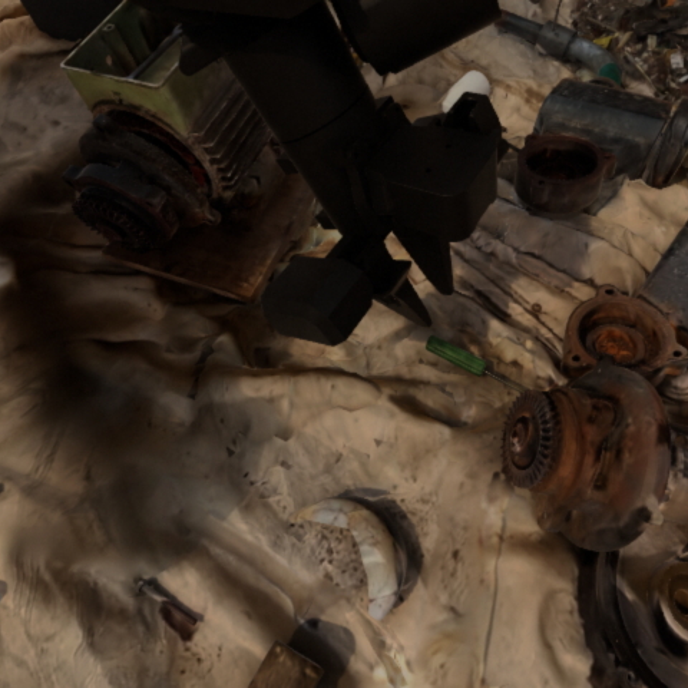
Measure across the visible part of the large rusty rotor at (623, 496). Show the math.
True size ≈ 10.0 cm
Edges: (588, 548), (674, 423)
Size in the image = sqrt((674 - 588)^2 + (548 - 423)^2) = 152 px
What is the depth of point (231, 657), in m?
0.322
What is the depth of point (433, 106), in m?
0.571
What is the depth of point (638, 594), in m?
0.322
